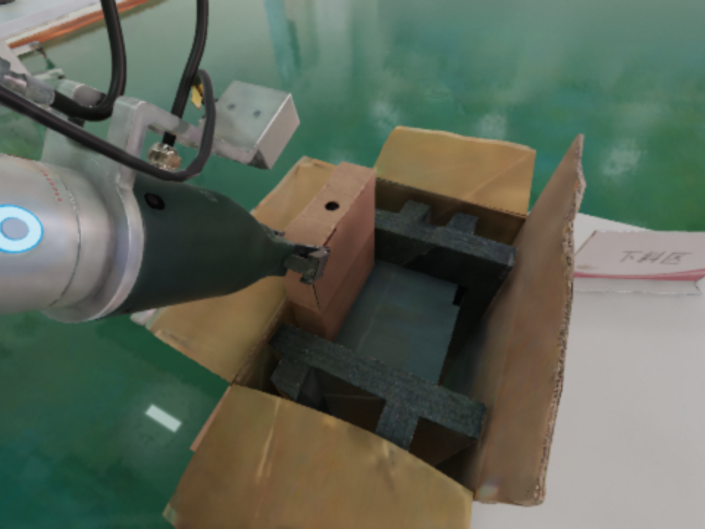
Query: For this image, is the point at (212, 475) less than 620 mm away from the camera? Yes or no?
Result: Yes.
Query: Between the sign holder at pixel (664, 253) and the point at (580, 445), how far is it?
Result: 284 mm.
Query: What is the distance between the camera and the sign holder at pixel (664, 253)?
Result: 438 mm.
